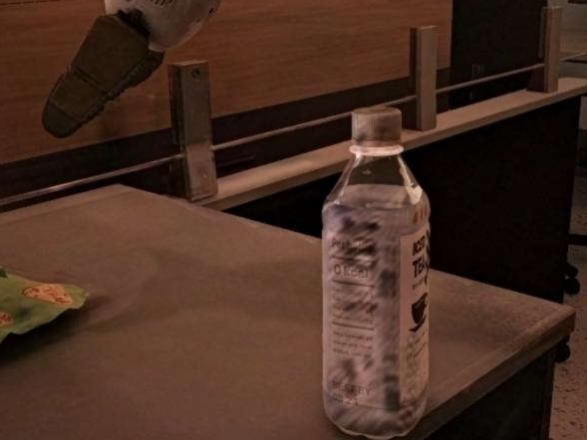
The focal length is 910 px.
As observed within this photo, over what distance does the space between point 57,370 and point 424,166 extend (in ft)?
4.326

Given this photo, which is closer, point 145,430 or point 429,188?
point 145,430

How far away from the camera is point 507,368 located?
0.682 metres

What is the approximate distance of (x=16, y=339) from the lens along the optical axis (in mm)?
719

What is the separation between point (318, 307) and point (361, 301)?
0.768ft

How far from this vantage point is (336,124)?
2.267 meters

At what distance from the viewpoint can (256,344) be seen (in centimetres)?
70.6

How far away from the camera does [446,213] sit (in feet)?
6.564

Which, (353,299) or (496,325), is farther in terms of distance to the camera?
(496,325)

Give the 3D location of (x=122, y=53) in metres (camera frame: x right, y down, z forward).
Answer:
(-0.127, -0.123, 0.675)

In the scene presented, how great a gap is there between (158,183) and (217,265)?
100.7cm

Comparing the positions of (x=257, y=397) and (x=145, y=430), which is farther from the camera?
(x=257, y=397)

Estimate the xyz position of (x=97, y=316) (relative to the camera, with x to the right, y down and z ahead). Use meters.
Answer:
(-0.164, 0.080, 0.762)

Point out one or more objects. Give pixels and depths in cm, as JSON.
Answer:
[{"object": "clear plastic bottle", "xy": [376, 270], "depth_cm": 53.4}]

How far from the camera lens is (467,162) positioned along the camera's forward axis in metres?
2.028

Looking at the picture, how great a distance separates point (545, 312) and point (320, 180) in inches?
35.35

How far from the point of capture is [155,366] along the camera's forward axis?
2.206ft

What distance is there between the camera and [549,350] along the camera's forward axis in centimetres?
77.6
